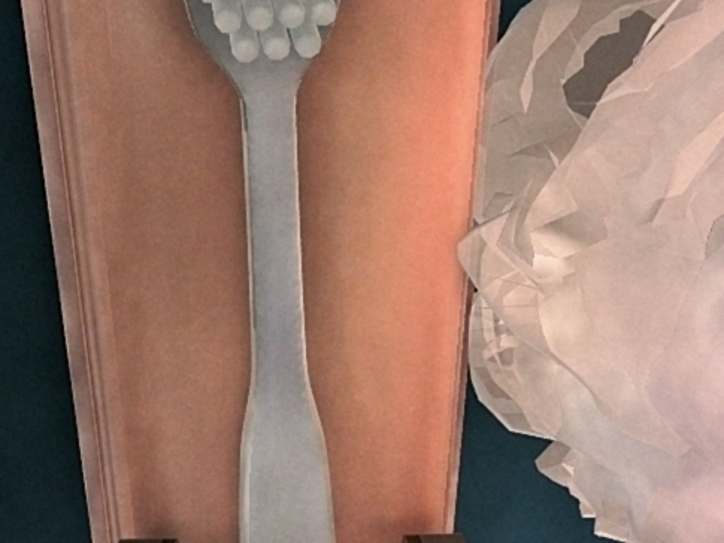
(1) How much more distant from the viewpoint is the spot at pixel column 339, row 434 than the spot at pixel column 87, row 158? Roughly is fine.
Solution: 1in
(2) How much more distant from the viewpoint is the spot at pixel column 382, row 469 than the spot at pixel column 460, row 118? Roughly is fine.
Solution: 1in
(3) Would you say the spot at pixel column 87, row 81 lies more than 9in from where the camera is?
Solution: nope
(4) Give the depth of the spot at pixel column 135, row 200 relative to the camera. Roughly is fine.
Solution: 5in
